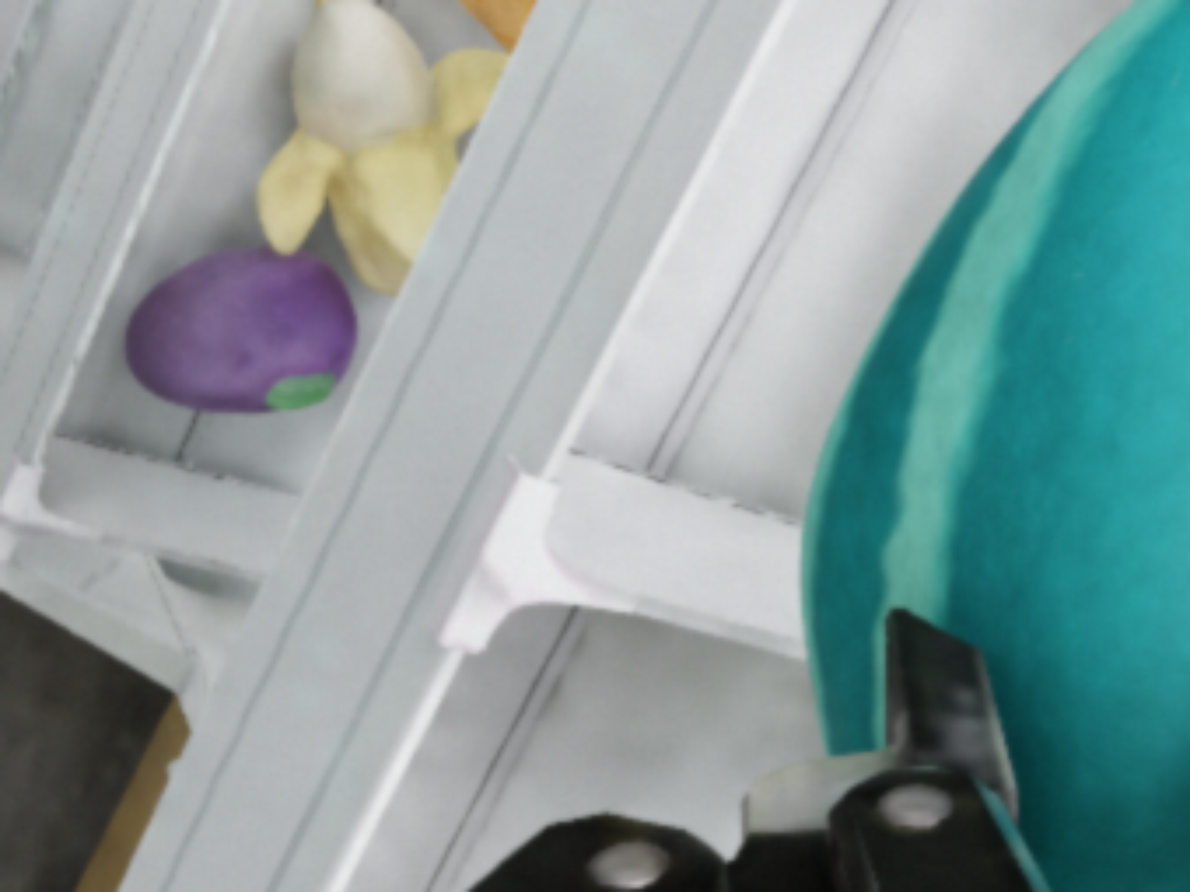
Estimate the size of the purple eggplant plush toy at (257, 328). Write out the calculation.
Physical size ≈ 8.3 cm
Endpoints: (126, 328), (356, 328)
Size in pixels = 356 - 126 = 230 px
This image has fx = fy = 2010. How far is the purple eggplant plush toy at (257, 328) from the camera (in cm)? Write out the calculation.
Depth = focal length · physical size / size in pixels = 2010 · 8.3 / 230 = 72.5 cm
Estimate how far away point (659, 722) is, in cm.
54.7
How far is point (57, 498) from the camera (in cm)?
72.1
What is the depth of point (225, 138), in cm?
75.2
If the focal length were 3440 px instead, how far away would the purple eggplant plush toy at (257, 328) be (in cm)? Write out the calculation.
Depth = focal length · physical size / size in pixels = 3440 · 8.3 / 230 = 124.1 cm
